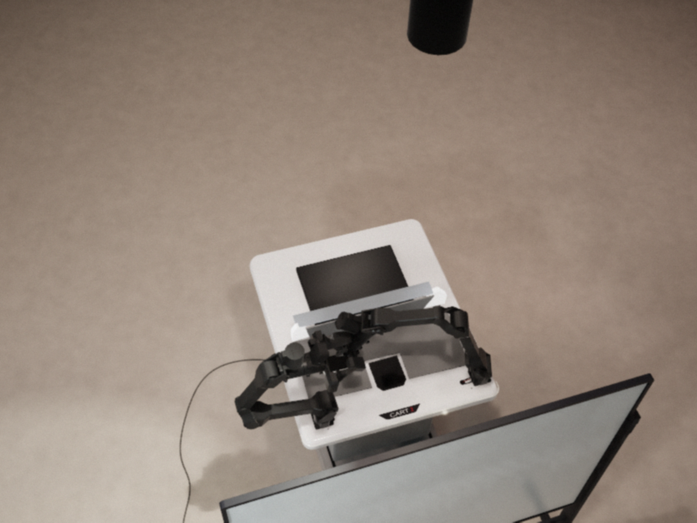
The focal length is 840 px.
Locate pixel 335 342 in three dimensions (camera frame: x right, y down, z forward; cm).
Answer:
(-3.9, 24.5, 254.5)

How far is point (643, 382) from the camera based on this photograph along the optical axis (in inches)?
89.77

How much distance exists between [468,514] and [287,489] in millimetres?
868

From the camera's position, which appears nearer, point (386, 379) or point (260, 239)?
point (386, 379)

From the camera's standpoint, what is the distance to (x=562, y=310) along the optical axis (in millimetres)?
3982

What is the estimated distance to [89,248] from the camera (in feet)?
13.563

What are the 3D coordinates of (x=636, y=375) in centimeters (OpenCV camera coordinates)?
(129.6, 51.2, 379.3)

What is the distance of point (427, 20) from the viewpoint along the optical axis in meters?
1.191

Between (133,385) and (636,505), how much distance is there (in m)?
2.186

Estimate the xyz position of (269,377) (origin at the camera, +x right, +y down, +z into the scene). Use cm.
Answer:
(-22.9, 33.4, 243.3)

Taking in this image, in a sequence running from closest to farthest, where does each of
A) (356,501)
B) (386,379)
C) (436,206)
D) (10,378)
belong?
(356,501)
(386,379)
(10,378)
(436,206)

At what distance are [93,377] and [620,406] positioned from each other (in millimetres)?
2332

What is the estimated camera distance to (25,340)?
3833mm

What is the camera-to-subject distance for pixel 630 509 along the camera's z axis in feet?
11.284

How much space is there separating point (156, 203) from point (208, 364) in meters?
0.983

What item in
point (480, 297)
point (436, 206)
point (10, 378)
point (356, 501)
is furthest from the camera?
point (436, 206)

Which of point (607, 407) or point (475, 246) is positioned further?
point (475, 246)

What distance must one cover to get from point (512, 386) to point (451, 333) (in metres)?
1.233

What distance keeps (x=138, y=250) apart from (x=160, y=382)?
29.22 inches

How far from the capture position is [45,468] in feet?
11.443

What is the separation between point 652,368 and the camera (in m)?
3.814

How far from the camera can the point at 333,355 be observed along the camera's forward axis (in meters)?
2.942
